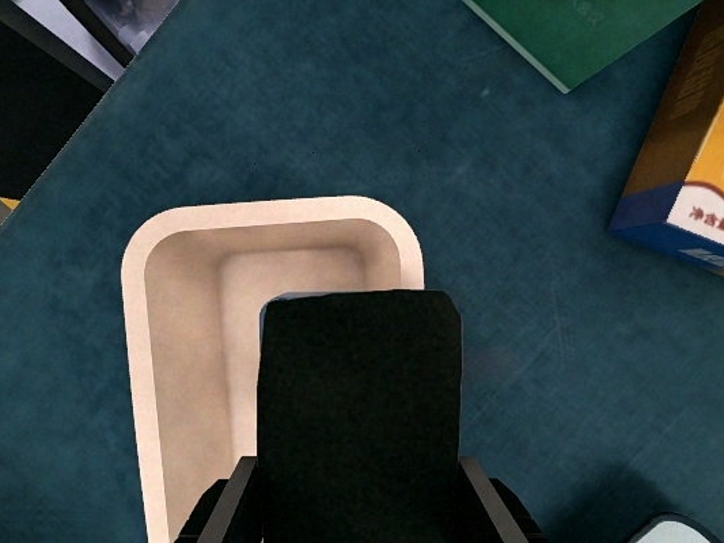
Distance of the black eraser near (364, 441) from the lens? Answer in m. Leave out the unit. Answer: 0.070
Is it the case that the spot at pixel (135, 37) lies farther from the camera than the spot at pixel (715, 56)? (Y/N) Answer: Y
Tell me: the spot at pixel (243, 270) or the spot at pixel (317, 368), which is nearer the camera? Answer: spot at pixel (317, 368)
Need depth of the spot at pixel (704, 194) from the camera. Answer in m. Leave out the unit. Answer: 0.135
Report the point-to-point distance between the black eraser near (364, 441) and the spot at pixel (715, 56). Answer in m. Leave out the unit. Answer: 0.238
Next, the distance between the spot at pixel (317, 368) and the spot at pixel (243, 270). Answer in m. Leave out the unit. Answer: 0.097
How distant is the spot at pixel (135, 37) from the spot at pixel (496, 3)? Answer in m. Leave out the unit. Answer: 0.353
If I'm looking through this camera, how far away is the spot at pixel (260, 450)? Answer in m. Leave out the unit. Answer: 0.068
